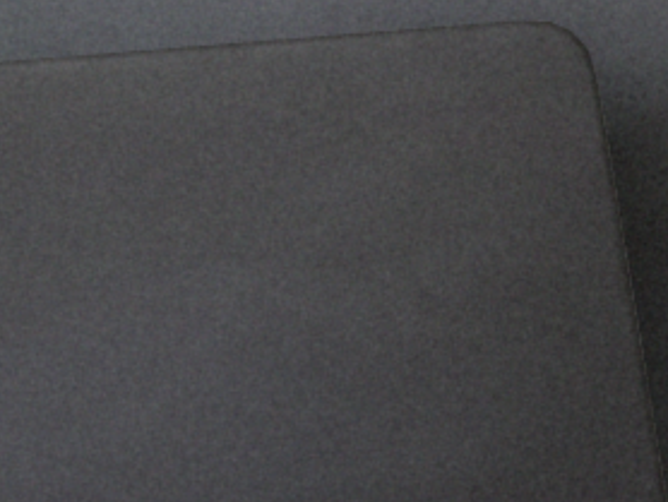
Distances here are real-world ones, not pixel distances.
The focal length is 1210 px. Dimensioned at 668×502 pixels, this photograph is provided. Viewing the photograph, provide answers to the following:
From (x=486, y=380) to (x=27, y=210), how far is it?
3.9 centimetres

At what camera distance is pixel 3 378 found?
0.307 feet

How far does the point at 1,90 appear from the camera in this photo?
0.326 ft

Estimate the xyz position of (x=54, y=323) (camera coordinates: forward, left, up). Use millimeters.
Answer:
(95, 22, -6)

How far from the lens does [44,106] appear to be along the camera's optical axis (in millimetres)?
99

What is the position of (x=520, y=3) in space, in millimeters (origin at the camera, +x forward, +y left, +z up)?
(154, -24, 31)

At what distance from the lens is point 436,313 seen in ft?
0.317

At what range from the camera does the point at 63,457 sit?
9.2 centimetres

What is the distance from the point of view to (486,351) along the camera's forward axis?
0.315 feet

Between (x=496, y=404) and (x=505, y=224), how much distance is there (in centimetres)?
1.5

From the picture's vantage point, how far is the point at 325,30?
15.2cm

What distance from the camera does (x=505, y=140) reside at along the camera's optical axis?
0.330 ft

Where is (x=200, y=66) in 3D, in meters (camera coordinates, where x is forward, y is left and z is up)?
(0.101, 0.011, 0.015)

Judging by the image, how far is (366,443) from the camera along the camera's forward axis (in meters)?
0.094
